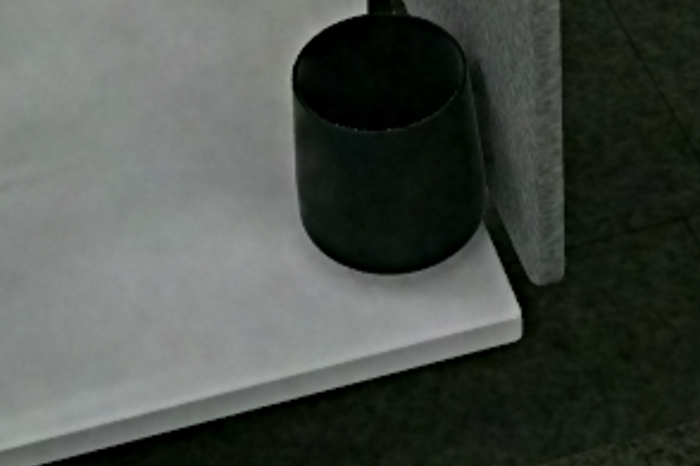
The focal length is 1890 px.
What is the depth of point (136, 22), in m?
1.383
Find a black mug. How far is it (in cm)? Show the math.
Location: (372, 200)
Edge pixels: (295, 144), (478, 124)
Apparent size = √((478 − 295)² + (144 − 124)²) = 184 px
True size ≈ 11.1 cm
Depth = focal length × true size ÷ apparent size = 1890 × 11.1 ÷ 184 = 114.0 cm
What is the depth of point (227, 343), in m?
1.148
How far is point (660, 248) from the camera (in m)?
1.925
